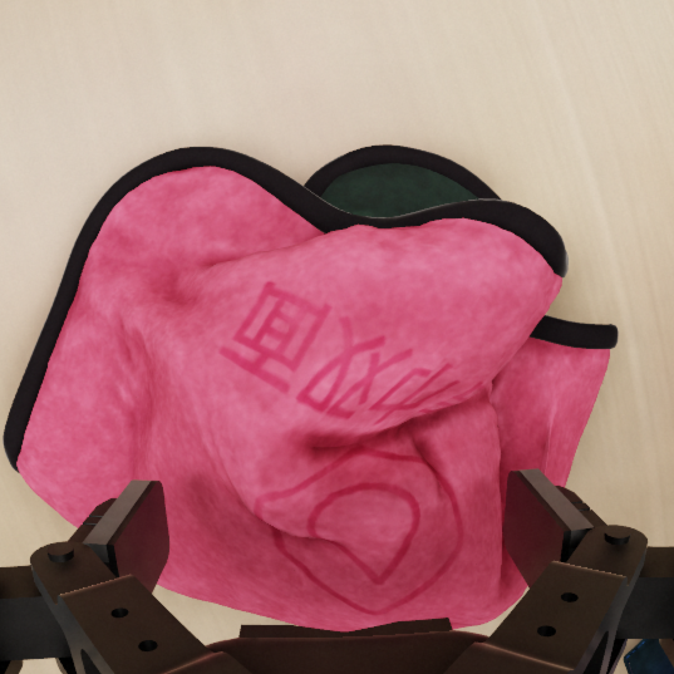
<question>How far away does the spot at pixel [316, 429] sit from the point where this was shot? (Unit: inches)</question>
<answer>Roughly 5.8 inches</answer>
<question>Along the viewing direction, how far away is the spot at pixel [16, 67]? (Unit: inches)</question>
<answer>Roughly 7.5 inches</answer>
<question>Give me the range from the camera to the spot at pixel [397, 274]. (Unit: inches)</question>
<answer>Roughly 5.8 inches</answer>
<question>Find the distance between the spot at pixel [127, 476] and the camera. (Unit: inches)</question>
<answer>Roughly 7.2 inches</answer>
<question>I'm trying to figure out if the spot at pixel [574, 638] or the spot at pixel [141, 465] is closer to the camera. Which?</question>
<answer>The spot at pixel [574, 638]</answer>
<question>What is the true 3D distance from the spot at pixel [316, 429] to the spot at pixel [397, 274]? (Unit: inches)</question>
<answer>Roughly 1.7 inches</answer>
